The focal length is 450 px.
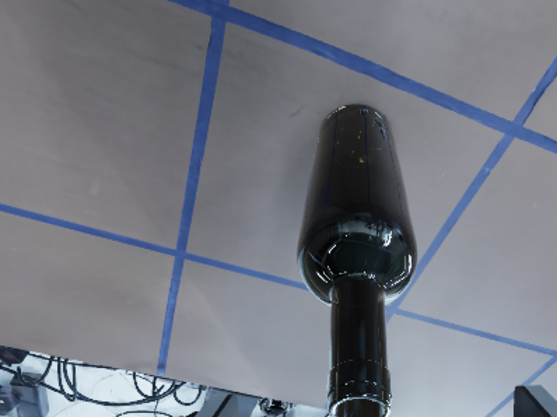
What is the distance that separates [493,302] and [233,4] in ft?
1.278

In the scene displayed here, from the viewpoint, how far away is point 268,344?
559mm

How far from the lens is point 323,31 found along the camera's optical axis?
1.110 feet

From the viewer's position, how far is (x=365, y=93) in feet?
1.175

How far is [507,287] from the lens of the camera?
1.489 feet

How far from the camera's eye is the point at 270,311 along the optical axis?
521 mm

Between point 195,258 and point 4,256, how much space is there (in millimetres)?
199

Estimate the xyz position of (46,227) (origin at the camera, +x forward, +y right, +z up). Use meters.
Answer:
(0.485, -0.222, -0.023)

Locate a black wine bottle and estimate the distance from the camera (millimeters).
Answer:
(378, 251), 229 millimeters

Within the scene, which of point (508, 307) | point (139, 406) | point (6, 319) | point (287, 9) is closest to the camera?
point (287, 9)

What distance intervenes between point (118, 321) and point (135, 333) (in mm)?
27

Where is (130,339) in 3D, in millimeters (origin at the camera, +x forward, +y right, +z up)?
(581, -180, -168)

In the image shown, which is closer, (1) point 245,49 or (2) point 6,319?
(1) point 245,49

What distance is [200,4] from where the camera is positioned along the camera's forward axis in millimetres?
342

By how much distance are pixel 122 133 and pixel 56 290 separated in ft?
0.765

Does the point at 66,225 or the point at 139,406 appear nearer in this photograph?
the point at 66,225

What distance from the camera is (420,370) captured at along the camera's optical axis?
1.827 feet

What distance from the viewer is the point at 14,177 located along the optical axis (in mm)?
453
